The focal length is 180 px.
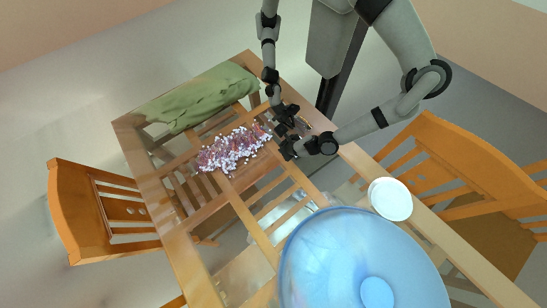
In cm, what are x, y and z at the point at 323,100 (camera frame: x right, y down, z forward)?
(30.5, -33.1, 113.4)

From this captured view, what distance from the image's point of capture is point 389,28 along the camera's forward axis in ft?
1.394

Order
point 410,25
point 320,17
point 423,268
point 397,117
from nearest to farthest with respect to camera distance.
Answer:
point 410,25 < point 397,117 < point 423,268 < point 320,17

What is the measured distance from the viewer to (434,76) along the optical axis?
0.403 meters

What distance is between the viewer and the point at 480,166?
0.536m

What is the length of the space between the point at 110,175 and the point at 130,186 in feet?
0.372

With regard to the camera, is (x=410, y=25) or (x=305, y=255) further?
(x=305, y=255)

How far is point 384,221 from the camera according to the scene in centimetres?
61.1

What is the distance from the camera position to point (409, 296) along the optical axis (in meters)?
0.489

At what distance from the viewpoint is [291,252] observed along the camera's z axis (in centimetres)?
61.8

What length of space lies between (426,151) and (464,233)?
69.9cm

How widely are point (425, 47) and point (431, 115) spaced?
261 millimetres

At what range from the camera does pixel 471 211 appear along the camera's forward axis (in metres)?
0.623

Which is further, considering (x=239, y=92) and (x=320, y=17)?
(x=239, y=92)

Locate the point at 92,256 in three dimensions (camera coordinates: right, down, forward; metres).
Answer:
(-0.471, 0.265, 0.477)

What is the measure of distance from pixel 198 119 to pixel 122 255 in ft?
2.008

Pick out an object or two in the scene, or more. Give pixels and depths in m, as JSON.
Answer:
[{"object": "chair", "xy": [90, 234], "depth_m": 0.511}, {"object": "white saucer", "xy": [389, 196], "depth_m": 0.708}, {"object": "green cloth", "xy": [209, 85], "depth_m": 0.992}]

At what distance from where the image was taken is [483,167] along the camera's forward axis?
1.742 ft
